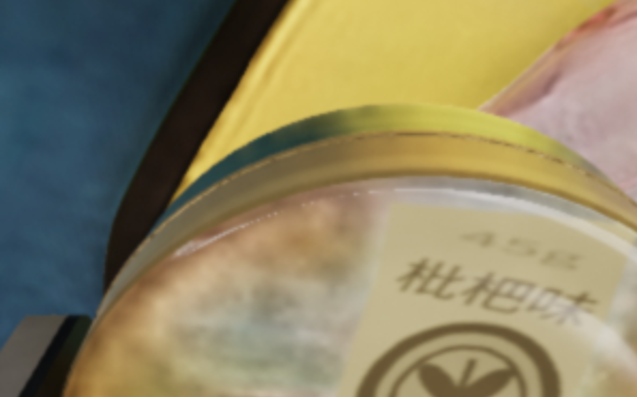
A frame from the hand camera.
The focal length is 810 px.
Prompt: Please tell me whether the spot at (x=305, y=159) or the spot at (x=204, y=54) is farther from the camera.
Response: The spot at (x=204, y=54) is further.

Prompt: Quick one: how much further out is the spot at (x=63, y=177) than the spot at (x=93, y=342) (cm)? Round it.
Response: By about 9 cm.

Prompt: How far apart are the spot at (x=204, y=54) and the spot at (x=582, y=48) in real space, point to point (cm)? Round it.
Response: Around 7 cm, point to point.

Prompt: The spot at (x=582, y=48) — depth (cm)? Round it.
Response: Somewhere near 14 cm.

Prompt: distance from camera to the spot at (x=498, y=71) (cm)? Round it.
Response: Roughly 15 cm.

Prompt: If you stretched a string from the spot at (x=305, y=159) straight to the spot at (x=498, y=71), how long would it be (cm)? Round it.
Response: Straight line: 8 cm.

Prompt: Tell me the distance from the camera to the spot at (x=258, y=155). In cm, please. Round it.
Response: I'd estimate 9 cm.

